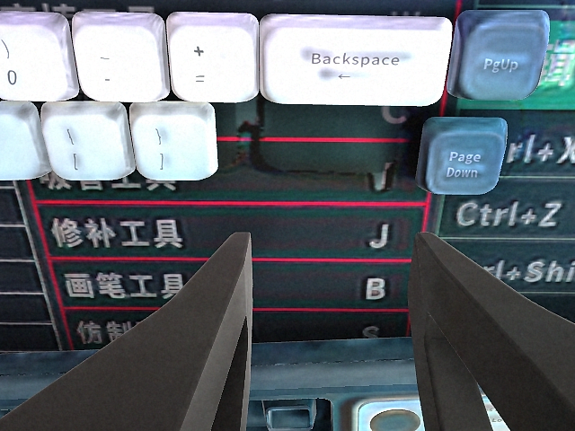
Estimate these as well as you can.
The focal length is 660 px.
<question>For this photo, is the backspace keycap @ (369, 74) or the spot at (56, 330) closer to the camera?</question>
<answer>Measured from the camera, the closer of the backspace keycap @ (369, 74) and the spot at (56, 330) is the backspace keycap @ (369, 74).</answer>
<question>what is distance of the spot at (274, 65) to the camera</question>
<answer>Along the camera's viewing axis, the spot at (274, 65) is 12.4 cm out.</answer>
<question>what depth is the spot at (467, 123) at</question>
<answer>Along the camera's viewing axis, the spot at (467, 123) is 13.4 cm out.</answer>
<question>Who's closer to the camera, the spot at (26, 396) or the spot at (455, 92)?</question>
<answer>The nearer to the camera, of the spot at (26, 396) and the spot at (455, 92), is the spot at (455, 92).</answer>
